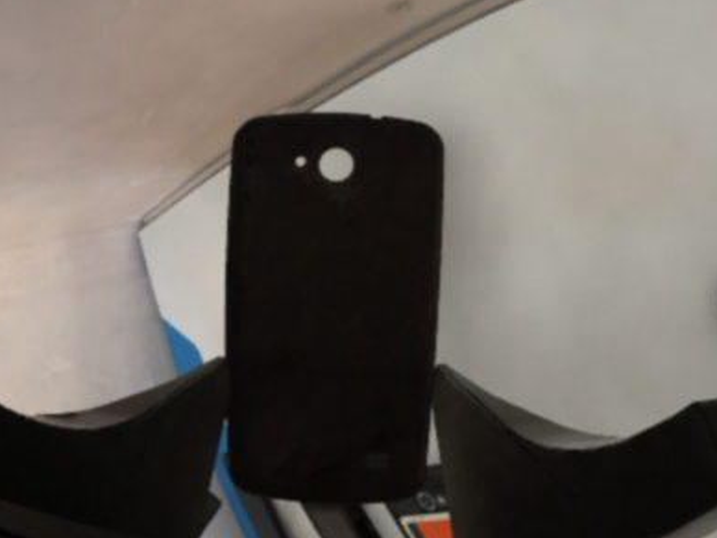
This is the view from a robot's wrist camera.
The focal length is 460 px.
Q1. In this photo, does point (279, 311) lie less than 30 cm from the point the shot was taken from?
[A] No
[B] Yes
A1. B

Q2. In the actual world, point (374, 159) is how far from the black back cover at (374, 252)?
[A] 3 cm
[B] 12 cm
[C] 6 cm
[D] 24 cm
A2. A

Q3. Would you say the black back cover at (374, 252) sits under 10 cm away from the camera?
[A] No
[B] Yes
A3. A

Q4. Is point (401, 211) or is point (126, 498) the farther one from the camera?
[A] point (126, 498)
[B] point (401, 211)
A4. B

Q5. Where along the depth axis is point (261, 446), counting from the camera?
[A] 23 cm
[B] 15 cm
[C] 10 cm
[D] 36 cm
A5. B

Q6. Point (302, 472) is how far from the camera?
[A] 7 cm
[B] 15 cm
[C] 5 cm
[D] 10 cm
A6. B

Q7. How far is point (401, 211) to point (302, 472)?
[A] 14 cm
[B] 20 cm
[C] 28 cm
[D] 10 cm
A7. D

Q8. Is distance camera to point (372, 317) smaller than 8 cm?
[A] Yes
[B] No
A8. B

